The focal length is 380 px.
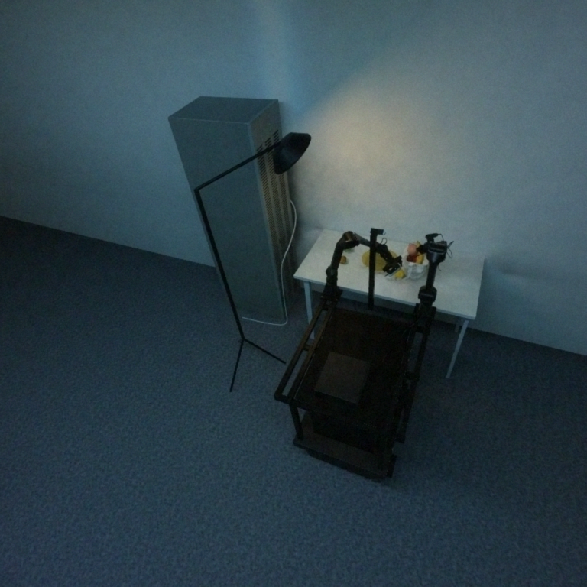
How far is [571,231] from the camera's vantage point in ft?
7.461

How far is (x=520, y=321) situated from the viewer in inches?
113.24

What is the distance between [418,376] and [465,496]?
89.4cm

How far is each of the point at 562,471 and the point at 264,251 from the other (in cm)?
239.3

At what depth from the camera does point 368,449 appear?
223.7cm

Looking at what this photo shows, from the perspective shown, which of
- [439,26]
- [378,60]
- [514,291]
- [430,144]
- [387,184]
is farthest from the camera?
[514,291]

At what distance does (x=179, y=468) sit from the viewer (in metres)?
2.563

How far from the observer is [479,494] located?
227.0cm

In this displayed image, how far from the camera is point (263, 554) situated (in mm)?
2167

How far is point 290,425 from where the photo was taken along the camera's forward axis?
269.7 centimetres

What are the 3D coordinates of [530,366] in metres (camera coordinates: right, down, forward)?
(1.774, 0.546, 2.828)

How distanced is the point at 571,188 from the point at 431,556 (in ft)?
7.157

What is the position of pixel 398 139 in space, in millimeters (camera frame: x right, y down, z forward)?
(645, -945, 2321)

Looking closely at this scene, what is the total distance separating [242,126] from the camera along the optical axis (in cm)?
220.4

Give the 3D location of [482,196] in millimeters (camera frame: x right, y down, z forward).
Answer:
(1174, -600, 2348)

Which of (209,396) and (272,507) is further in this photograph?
(209,396)

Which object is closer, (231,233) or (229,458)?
(229,458)

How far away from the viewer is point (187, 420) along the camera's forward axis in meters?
2.804

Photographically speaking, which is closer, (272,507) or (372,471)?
(372,471)

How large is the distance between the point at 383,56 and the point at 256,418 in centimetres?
243.1

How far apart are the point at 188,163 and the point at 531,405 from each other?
288.5cm

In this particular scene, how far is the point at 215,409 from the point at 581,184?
273.2 centimetres

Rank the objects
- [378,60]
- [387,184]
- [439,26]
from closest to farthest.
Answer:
[439,26]
[378,60]
[387,184]
